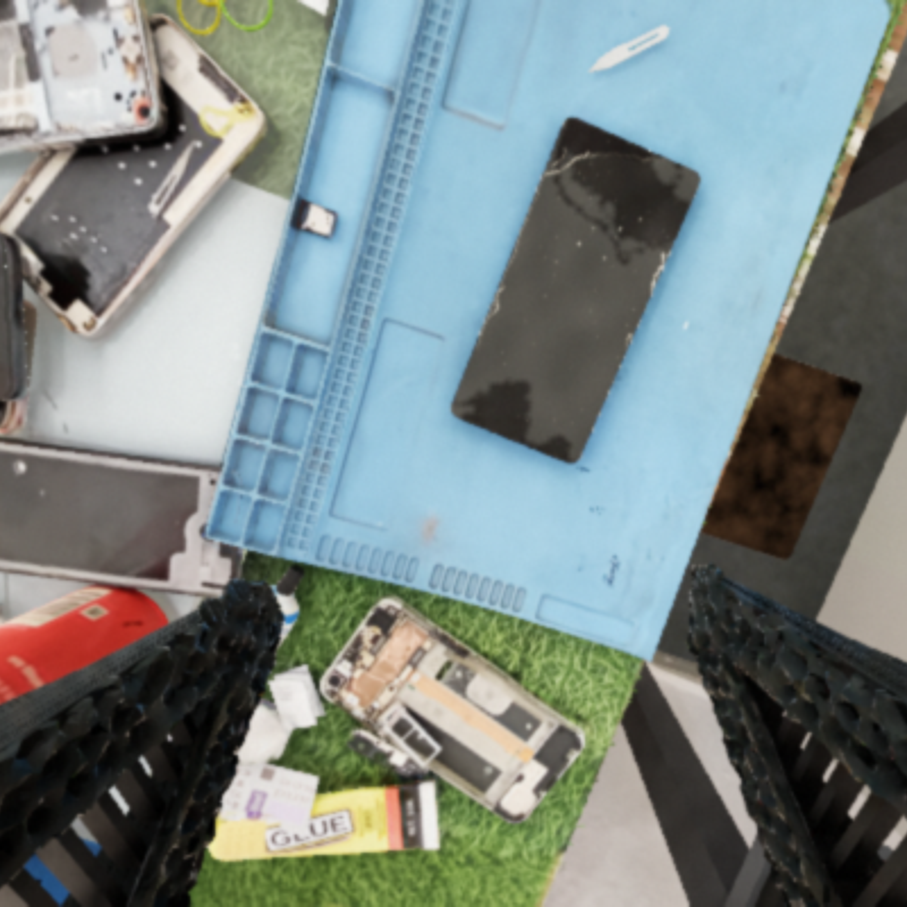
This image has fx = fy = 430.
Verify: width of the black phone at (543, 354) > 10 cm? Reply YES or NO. NO
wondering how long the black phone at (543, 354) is 15.8 cm
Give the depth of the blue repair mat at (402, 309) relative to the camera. 22.4 cm
